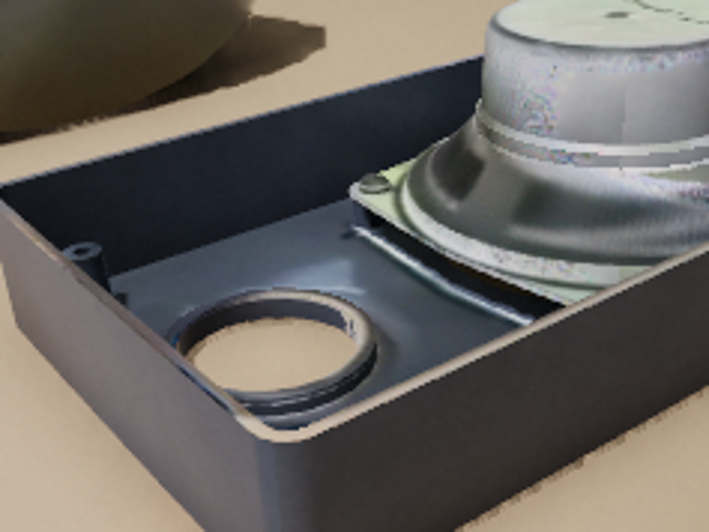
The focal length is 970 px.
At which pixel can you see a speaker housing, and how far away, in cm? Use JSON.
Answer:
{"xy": [477, 425], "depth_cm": 9.7}

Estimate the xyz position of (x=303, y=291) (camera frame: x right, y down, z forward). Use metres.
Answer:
(-0.007, 0.004, 0.141)

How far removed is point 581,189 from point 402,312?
3.0 centimetres

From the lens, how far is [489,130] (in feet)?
0.486

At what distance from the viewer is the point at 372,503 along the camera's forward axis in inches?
3.58

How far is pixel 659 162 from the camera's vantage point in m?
0.136

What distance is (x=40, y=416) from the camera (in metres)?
0.124

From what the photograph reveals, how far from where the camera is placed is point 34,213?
0.141m

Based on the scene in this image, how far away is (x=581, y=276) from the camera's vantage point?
133 mm

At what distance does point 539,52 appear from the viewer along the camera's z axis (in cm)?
13.6

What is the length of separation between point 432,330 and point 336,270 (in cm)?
2.3

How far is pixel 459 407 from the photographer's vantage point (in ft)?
0.308

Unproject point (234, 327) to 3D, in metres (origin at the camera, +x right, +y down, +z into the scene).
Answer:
(-0.018, 0.009, 0.142)
